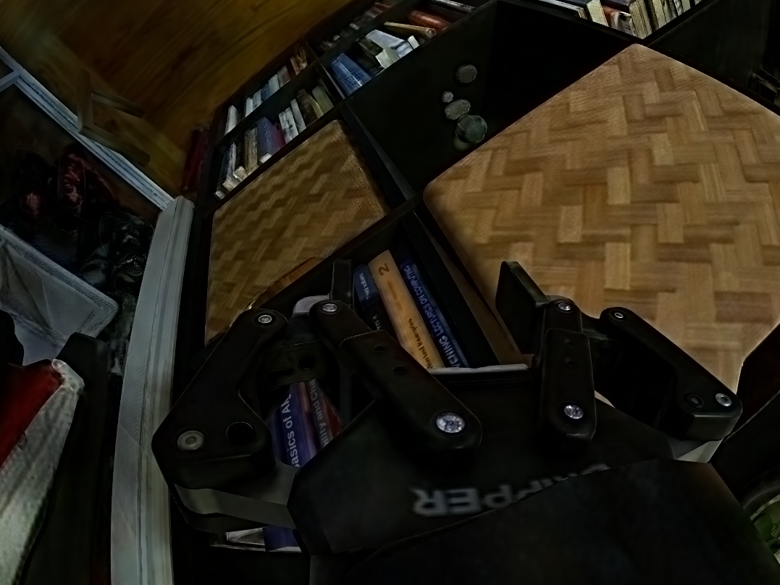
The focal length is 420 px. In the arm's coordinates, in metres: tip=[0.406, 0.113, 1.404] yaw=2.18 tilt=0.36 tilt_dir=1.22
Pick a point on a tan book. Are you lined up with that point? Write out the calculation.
Tan book: pixel (395, 299)
Where the gripper would land: (277, 5)
Offset right in the picture ~ 0.048 m
Offset up in the picture ~ -0.175 m
Picture right, in the arm's axes = (cos(yaw), sin(yaw)) = (cos(2.18), sin(2.18)) = (-0.572, 0.820)
Picture up, in the arm's axes = (-sin(yaw), cos(yaw)) = (-0.820, -0.572)
Move = offset right * picture right + offset up * picture up = 0.048 * (-0.572, 0.820) + (-0.175) * (-0.820, -0.572) = (0.116, 0.139) m
Target = tip + move = (0.406, 0.113) + (0.116, 0.139) = (0.522, 0.252) m
Distance to move = sqrt(0.116**2 + 0.139**2) = 0.181 m
Lined up (within 0.02 m)? 0.181 >= 0.02, so no
